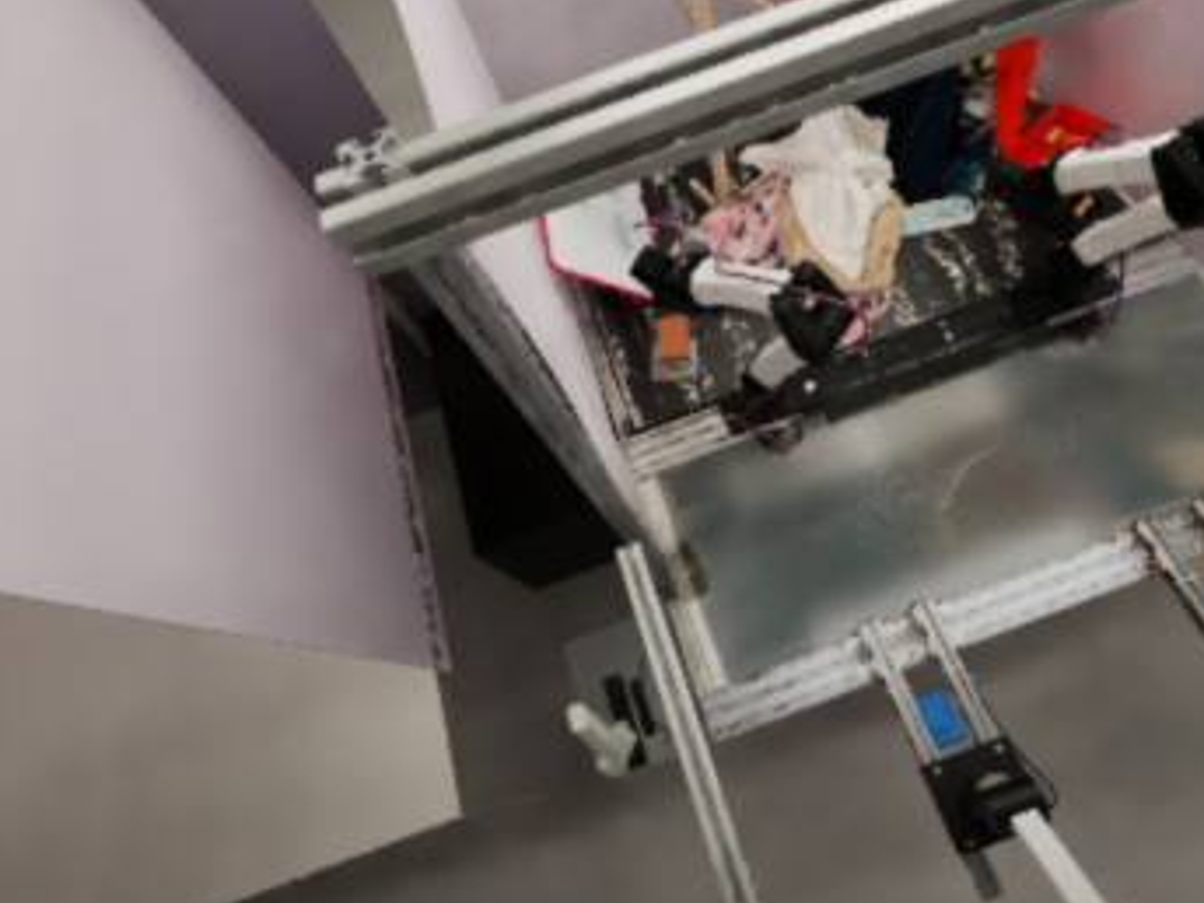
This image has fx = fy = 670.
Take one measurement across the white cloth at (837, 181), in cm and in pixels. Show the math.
Physical size ~ 26.1 cm
Endpoints: (798, 216), (885, 141)
Size in pixels = sqrt((885 - 798)**2 + (216 - 141)**2) = 115 px
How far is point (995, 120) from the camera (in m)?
1.347
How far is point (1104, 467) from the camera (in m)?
1.187
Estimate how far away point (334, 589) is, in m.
1.008
